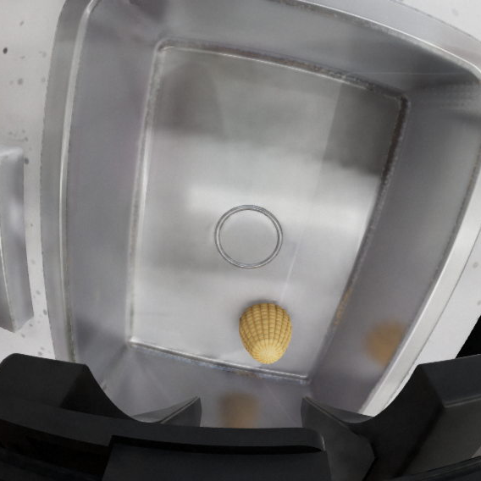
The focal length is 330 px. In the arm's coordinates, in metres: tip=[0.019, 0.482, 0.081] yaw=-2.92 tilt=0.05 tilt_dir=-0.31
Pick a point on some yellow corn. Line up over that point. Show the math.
Yellow corn: at (264, 343)
Where the gripper would land: (254, 355)
Offset right in the image: about 0.006 m
Offset up in the image: about 0.009 m
Image right, in the arm's axes = (cos(yaw), sin(yaw)) = (cos(-2.92), sin(-2.92)) = (-0.976, -0.220)
Image up, in the arm's axes = (-sin(yaw), cos(yaw)) = (0.220, -0.976)
Move = offset right * image right + offset up * image up = 0.006 * (-0.976, -0.220) + 0.009 * (0.220, -0.976) = (-0.004, -0.010) m
Target = tip + move = (0.019, 0.482) + (-0.004, -0.010) = (0.015, 0.472) m
Distance to move = sqrt((-0.004)^2 + (-0.010)^2) = 0.011 m
Lined up before moving (within 0.02 m)? 0.011 < 0.02, so yes
